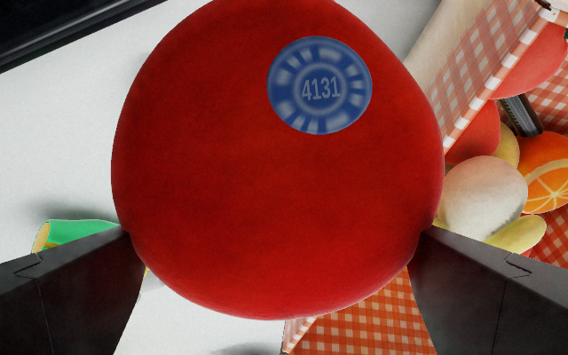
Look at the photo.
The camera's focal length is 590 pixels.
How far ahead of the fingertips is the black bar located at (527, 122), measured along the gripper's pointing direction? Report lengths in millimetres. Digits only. 198
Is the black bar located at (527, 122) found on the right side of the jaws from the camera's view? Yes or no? Yes
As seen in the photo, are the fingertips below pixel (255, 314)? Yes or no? No
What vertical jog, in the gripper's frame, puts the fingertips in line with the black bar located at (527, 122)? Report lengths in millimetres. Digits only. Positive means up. -44
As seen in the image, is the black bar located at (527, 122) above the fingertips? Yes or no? Yes
